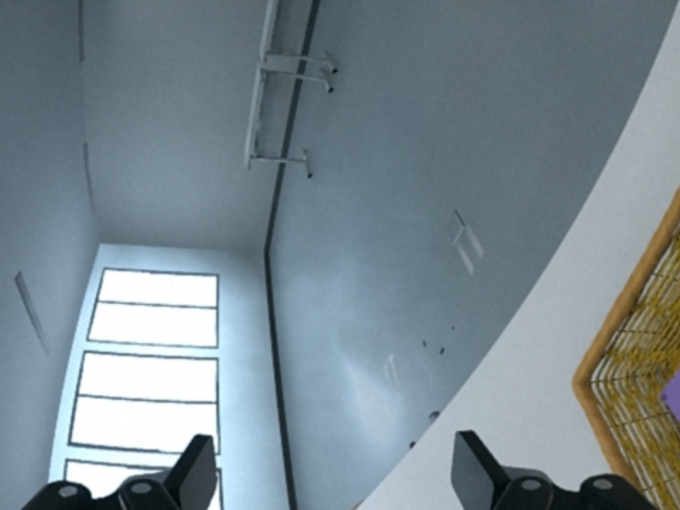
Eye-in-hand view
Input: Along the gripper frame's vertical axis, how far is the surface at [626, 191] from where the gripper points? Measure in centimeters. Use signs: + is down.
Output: -11.3
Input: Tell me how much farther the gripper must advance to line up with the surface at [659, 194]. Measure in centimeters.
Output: 12.3
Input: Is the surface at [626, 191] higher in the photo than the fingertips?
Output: yes
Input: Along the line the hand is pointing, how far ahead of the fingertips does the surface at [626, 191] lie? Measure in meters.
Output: 0.155
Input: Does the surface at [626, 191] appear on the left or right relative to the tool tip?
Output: right
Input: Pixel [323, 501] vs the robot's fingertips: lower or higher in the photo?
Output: lower
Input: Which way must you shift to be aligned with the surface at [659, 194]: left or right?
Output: right
